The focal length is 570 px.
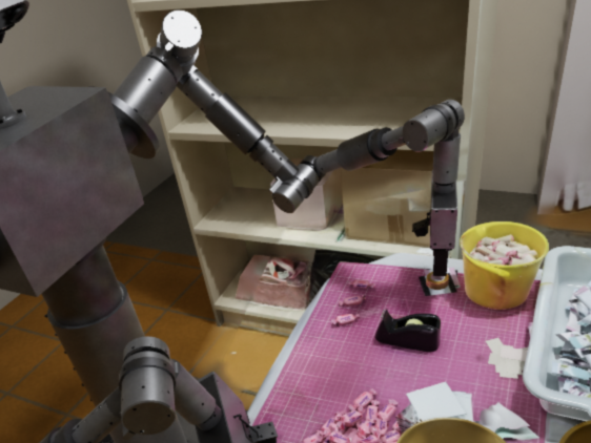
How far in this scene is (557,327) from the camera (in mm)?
1047

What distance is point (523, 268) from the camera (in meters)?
1.043

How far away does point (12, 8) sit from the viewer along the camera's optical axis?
0.826 metres

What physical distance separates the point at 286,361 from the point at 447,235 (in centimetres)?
37.6

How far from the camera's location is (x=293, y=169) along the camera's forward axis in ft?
4.090

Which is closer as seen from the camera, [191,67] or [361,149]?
[361,149]

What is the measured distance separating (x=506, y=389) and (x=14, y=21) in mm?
942

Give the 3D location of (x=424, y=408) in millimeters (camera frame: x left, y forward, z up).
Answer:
(-196, 823, -284)

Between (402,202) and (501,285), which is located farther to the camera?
(402,202)

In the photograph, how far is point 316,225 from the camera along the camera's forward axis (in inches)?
76.20

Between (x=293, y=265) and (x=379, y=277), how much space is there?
0.930 m

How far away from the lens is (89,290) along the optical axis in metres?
0.995

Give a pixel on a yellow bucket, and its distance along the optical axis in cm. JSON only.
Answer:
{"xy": [506, 282], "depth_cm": 106.4}

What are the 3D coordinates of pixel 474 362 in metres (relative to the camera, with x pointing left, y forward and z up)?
(-0.322, 0.997, -0.256)

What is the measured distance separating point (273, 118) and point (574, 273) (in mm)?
1037

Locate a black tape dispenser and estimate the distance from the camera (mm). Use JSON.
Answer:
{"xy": [408, 327], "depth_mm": 1027}

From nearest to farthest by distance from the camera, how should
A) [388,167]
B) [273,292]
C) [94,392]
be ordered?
[94,392] < [388,167] < [273,292]

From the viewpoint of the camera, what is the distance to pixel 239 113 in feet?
4.021

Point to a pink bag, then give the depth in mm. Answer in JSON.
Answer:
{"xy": [284, 274], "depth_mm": 2130}

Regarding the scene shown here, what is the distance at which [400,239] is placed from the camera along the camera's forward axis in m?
1.796
